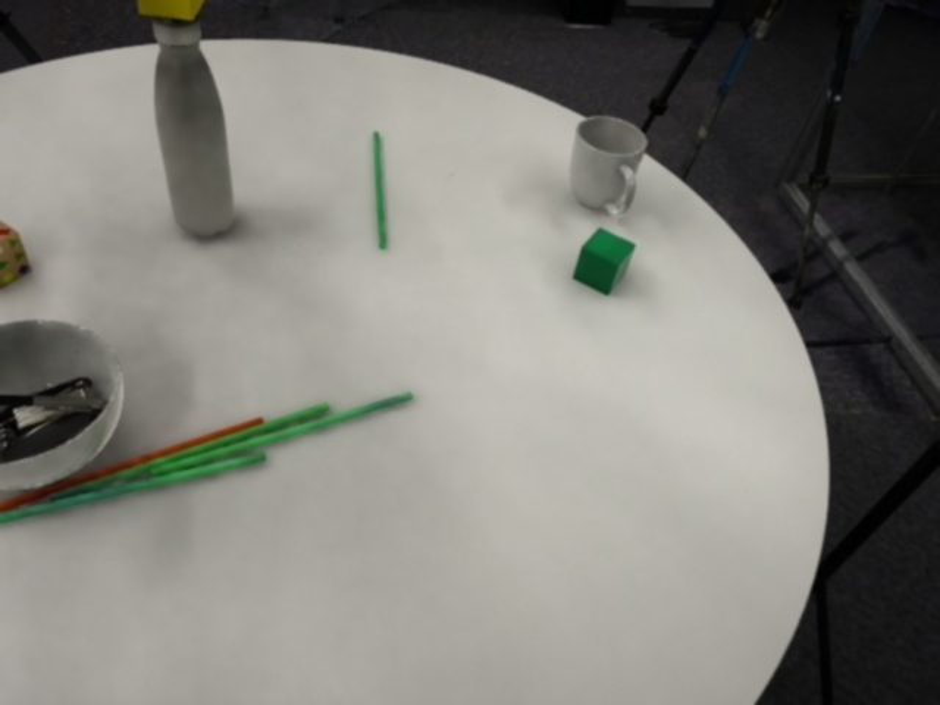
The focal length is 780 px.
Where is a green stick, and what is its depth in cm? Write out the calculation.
Pixel: (376, 406)
Edges: (151, 473), (412, 395)
Span in pixels = √((412 − 151)² + (473 − 395)²) = 272 px
True span ≈ 24.7 cm
Distance from the camera = focal length × true span ÷ span in pixels = 780 × 24.7 ÷ 272 = 70.8 cm
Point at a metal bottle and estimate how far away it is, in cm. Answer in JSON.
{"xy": [210, 201], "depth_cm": 87.1}
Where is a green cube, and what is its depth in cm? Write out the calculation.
Pixel: (604, 253)
Edges: (589, 287), (616, 235)
Span in pixels = √((616 − 589)² + (287 − 235)²) = 59 px
True span ≈ 6.9 cm
Distance from the camera = focal length × true span ÷ span in pixels = 780 × 6.9 ÷ 59 = 91.2 cm
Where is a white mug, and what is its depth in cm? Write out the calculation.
Pixel: (592, 185)
Edges: (593, 209), (615, 119)
Span in pixels = √((615 − 593)² + (209 − 119)²) = 93 px
True span ≈ 12.2 cm
Distance from the camera = focal length × true span ÷ span in pixels = 780 × 12.2 ÷ 93 = 102.3 cm
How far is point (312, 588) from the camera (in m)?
0.632
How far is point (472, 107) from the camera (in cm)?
118.4
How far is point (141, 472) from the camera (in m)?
0.680
